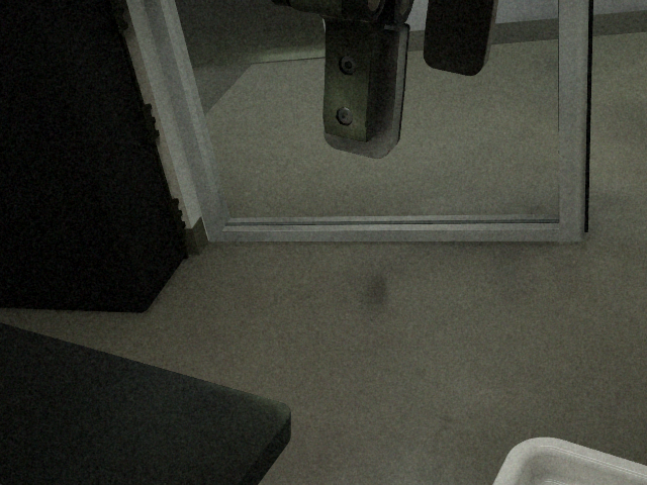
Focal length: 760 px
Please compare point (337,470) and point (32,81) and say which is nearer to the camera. It's point (337,470).
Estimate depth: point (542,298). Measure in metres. The depth is 1.91 m.
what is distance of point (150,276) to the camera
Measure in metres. Roughly 2.13 m.
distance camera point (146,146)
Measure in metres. Around 2.11 m.
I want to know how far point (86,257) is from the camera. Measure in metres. Roughly 2.05 m from the viewpoint.
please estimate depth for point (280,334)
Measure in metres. 1.95 m from the camera.
